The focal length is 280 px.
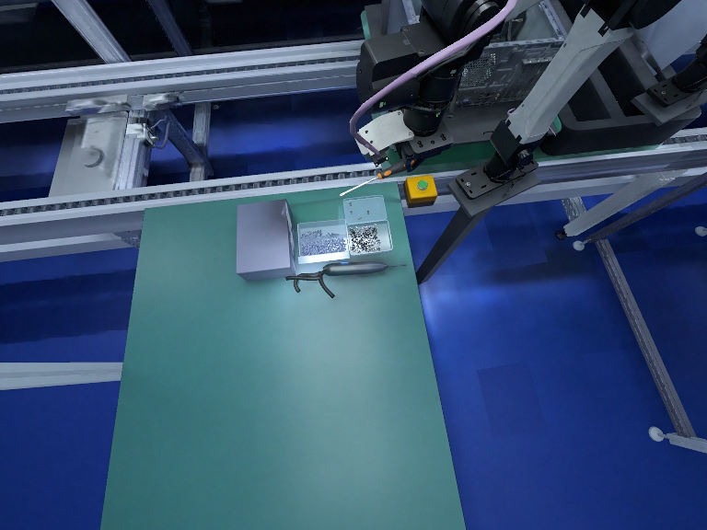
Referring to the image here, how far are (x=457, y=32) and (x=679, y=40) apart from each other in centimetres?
106.1

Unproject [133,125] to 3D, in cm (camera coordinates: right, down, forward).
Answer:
(-82.5, -52.4, 106.0)

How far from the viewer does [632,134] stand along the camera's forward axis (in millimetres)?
814

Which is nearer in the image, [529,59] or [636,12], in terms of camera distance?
[636,12]

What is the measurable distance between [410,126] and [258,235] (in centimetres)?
45.6

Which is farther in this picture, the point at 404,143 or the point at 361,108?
the point at 404,143

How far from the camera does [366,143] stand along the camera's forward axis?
1.231 ft

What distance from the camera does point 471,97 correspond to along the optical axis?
2.507ft

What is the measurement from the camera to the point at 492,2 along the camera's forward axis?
0.253 meters

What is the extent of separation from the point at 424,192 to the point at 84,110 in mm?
1266

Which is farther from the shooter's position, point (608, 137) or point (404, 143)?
point (608, 137)

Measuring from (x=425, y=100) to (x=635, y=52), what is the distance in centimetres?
102.3

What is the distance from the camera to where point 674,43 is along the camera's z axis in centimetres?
81.3

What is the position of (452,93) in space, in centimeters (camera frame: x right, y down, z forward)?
(12.6, -21.9, 36.0)

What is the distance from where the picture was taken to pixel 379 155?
0.415m

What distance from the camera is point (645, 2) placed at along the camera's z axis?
0.315 m

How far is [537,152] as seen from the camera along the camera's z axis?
0.873 metres
